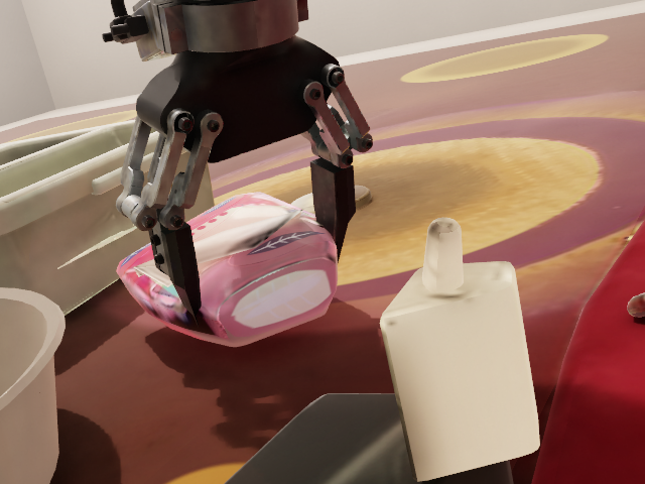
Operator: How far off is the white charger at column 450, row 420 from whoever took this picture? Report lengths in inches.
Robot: 8
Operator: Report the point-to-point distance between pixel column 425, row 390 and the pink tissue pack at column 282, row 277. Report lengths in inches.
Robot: 7
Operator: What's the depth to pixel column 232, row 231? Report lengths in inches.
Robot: 16
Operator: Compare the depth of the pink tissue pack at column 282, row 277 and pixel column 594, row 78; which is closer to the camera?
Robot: pink tissue pack at column 282, row 277
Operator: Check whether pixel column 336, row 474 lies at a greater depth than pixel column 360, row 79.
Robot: no
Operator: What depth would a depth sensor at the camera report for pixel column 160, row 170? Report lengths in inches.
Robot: 13
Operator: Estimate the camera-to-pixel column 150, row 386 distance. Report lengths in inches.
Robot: 16
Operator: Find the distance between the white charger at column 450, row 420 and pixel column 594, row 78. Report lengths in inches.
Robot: 34
